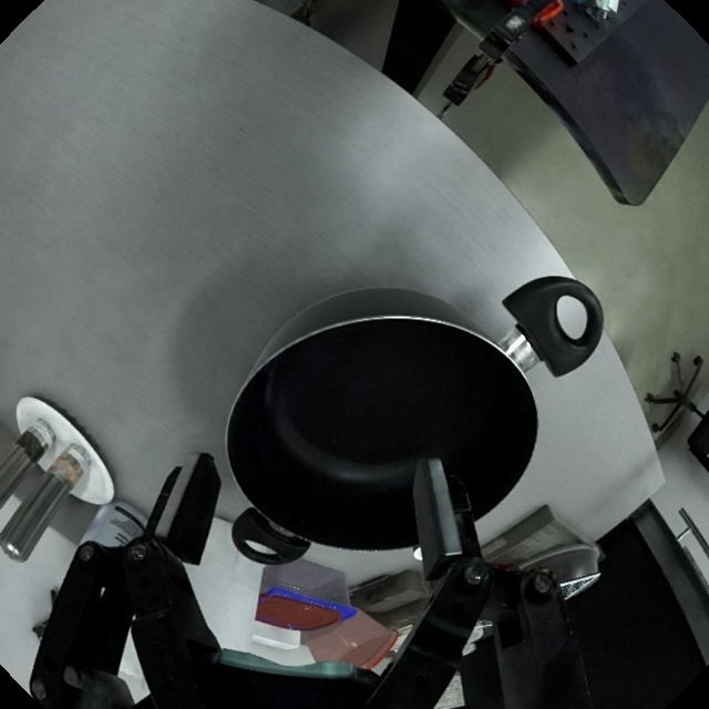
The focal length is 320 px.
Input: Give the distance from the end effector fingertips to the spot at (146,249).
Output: 26.8 cm
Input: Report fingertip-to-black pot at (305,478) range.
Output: 24.4 cm
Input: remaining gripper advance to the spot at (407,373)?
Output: 17.7 cm
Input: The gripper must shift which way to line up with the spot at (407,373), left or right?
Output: right
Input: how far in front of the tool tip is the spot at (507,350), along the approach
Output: 9.2 cm
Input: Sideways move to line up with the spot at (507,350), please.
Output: 11.6 cm right
